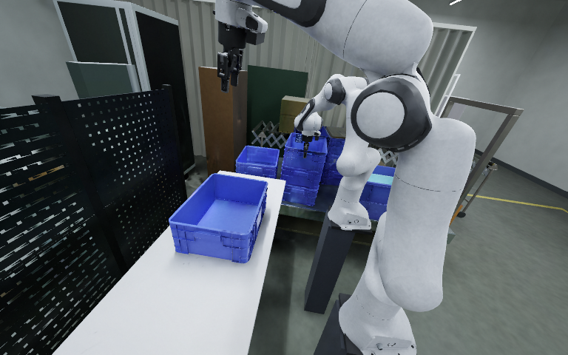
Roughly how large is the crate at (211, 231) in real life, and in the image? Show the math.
Physical size ≈ 36.8 cm
Opposite edges: (178, 209), (260, 223)
Size in the image = √((260 − 178)² + (223 − 209)²) = 83 px
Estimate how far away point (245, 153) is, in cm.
179.6
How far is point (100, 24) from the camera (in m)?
1.56
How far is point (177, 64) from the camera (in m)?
2.08
